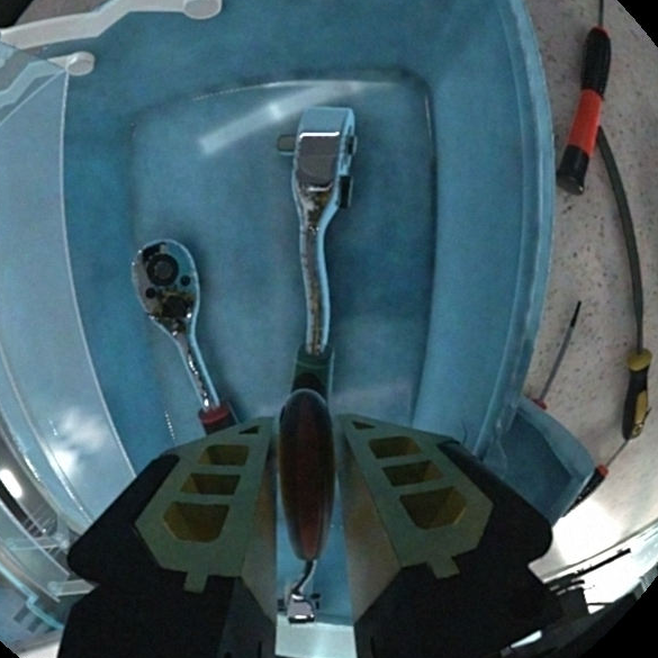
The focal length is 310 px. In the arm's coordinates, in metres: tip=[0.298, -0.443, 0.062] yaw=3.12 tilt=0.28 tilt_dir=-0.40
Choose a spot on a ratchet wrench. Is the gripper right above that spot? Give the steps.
Ratchet wrench: at (165, 284)
Where the gripper would land: (318, 389)
Offset right in the picture ~ -0.063 m
Offset up in the picture ~ 0.040 m
Picture right, in the arm's axes = (cos(yaw), sin(yaw)) = (cos(3.12), sin(3.12)) = (-1.000, 0.022)
Picture up, in the arm's axes = (-sin(yaw), cos(yaw)) = (-0.022, -1.000)
Move = offset right * picture right + offset up * picture up = -0.063 * (-1.000, 0.022) + 0.040 * (-0.022, -1.000) = (0.062, -0.041) m
Target = tip + move = (0.298, -0.443) + (0.062, -0.041) = (0.360, -0.484) m
Length of the move = sqrt(0.062**2 + (-0.041)**2) = 0.074 m
Lined up (within 0.02 m)? 0.074 >= 0.02, so no
